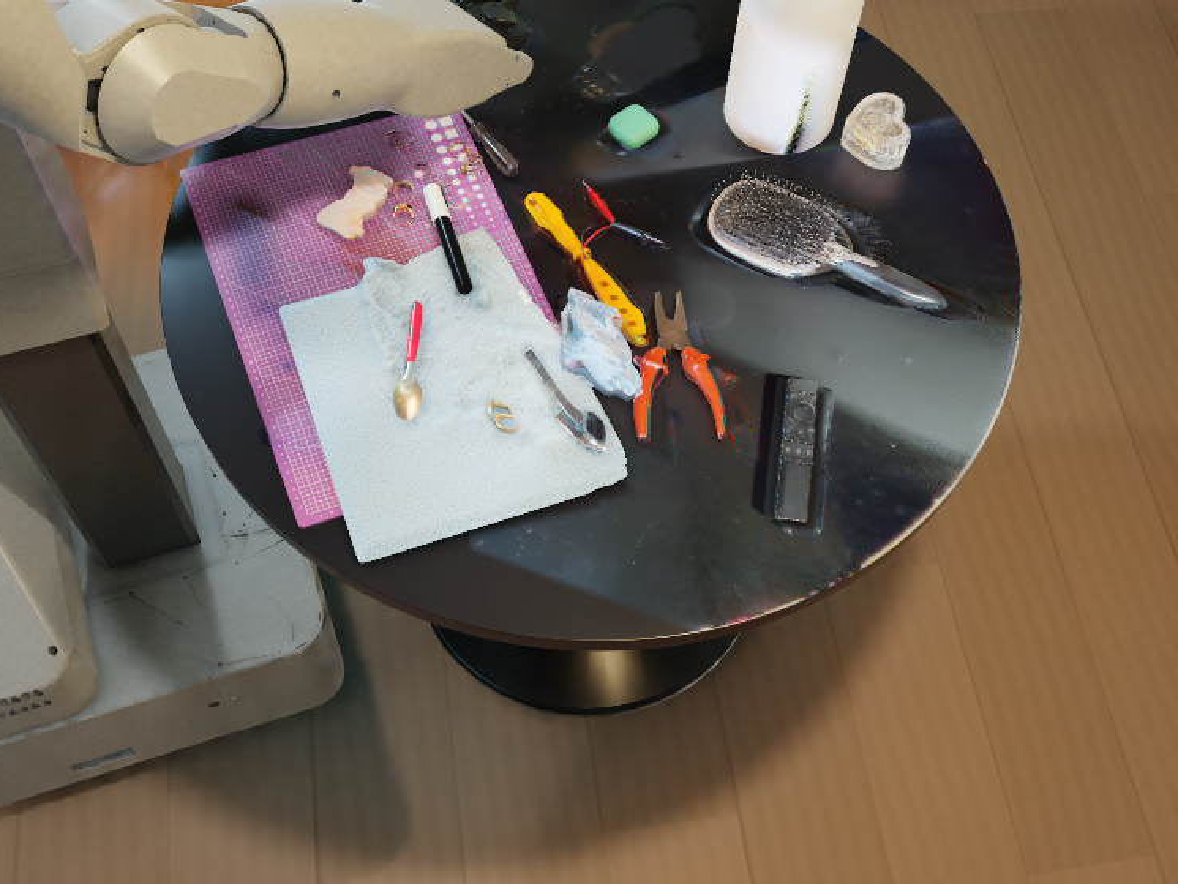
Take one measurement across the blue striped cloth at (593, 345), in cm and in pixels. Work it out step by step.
Physical size ≈ 6.4 cm
Opposite edges: (562, 355), (624, 337)
Size in the image = √((624 − 562)² + (355 − 337)²) = 65 px
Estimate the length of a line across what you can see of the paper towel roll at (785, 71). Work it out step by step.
Physical size ≈ 12.2 cm
Opposite edges: (731, 62), (842, 81)
Size in the image = √((842 − 731)² + (81 − 62)²) = 113 px
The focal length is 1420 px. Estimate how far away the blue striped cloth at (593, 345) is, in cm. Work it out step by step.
Depth = focal length × physical size / size in the image = 1420 × 6.4 / 65 = 139.8 cm
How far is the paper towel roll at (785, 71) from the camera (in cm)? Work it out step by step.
Depth = focal length × physical size / size in the image = 1420 × 12.2 / 113 = 153.3 cm
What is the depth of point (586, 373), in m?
1.39
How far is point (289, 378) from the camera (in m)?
1.38
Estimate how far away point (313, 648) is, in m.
1.77
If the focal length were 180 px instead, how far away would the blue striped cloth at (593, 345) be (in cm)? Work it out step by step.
Depth = focal length × physical size / size in the image = 180 × 6.4 / 65 = 17.7 cm
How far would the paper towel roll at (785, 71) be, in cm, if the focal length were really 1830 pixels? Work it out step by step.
Depth = focal length × physical size / size in the image = 1830 × 12.2 / 113 = 197.6 cm
